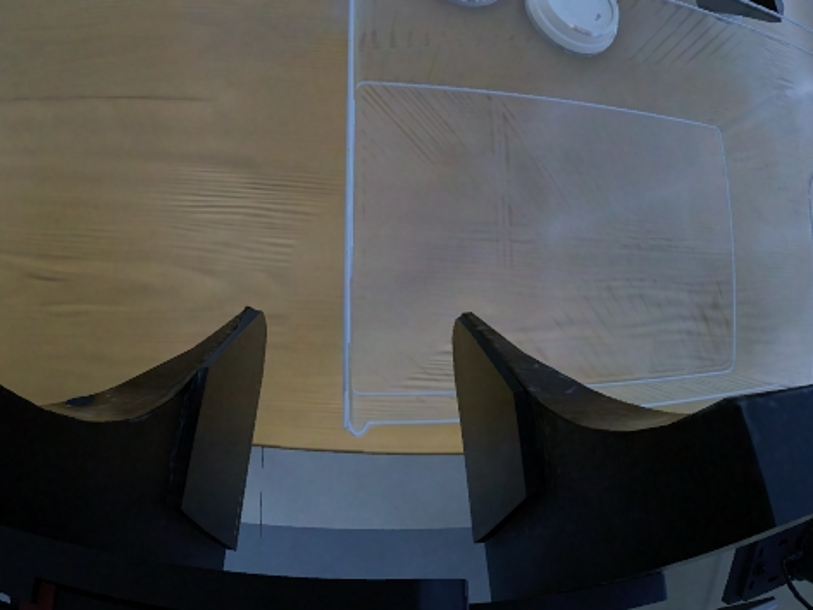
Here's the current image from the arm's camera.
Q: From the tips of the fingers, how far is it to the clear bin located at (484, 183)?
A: About 22.4 centimetres straight-line.
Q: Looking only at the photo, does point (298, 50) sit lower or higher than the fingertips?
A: In the photo, point (298, 50) appears higher than the fingertips.
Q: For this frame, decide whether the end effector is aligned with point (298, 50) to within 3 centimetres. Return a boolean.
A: false
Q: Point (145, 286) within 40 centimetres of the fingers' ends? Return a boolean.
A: true
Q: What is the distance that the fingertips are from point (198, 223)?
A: 21.2 centimetres away.
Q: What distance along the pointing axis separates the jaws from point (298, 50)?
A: Point (298, 50): 24.9 centimetres.
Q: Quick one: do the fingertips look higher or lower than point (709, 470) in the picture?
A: The fingertips are higher in the picture.
